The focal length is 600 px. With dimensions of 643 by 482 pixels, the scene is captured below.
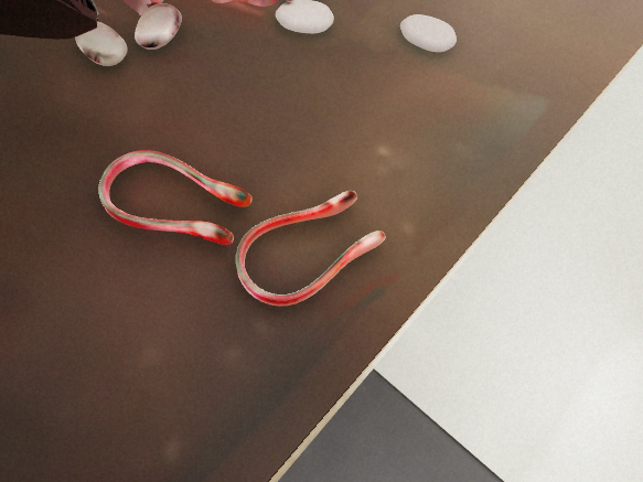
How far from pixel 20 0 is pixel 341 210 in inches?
3.40

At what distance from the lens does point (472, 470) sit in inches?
20.43

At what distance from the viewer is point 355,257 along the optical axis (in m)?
0.151

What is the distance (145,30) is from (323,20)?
5.4 centimetres

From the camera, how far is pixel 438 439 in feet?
1.732

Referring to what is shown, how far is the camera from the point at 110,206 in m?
0.149

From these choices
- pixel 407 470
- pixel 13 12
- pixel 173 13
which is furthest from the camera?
pixel 407 470

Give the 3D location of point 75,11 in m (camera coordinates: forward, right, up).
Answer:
(0.136, -0.057, 0.053)

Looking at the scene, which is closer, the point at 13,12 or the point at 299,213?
the point at 13,12

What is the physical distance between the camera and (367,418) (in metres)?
0.530

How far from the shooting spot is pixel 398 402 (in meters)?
0.539

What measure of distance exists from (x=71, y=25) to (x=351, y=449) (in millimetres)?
448

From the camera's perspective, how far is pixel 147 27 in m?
0.176

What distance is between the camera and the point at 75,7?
13.5 cm

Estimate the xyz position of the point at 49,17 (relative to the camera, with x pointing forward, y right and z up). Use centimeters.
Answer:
(13.4, -6.2, 5.1)

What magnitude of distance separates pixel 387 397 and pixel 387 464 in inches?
2.25

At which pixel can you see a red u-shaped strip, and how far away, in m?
(319, 211), 0.152 m

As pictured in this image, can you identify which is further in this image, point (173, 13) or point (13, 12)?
point (173, 13)
